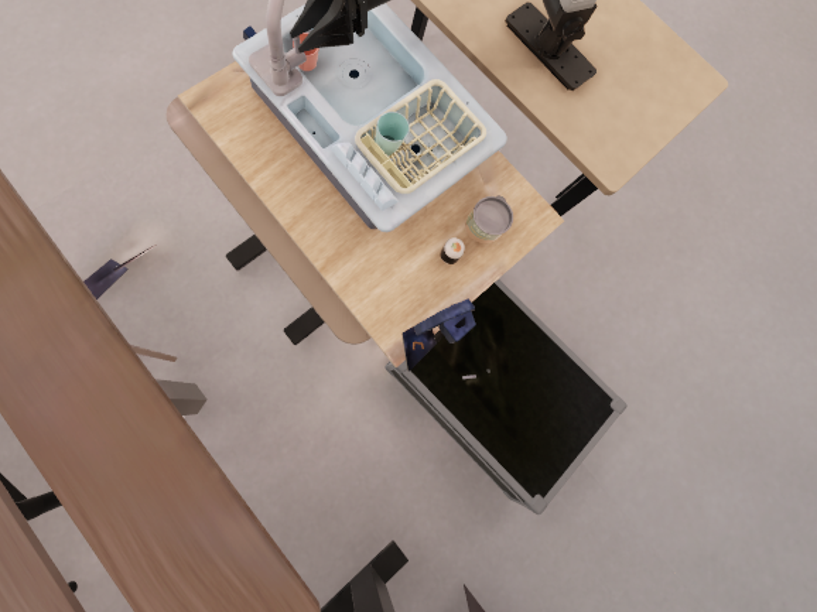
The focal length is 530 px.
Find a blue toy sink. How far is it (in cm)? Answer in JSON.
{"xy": [348, 101], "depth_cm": 91.0}
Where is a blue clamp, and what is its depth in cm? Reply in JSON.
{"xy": [414, 339], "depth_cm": 83.2}
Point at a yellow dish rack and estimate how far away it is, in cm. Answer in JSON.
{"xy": [365, 143], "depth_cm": 84.8}
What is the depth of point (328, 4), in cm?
75.4
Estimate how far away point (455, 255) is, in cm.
84.8
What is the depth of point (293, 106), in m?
0.853
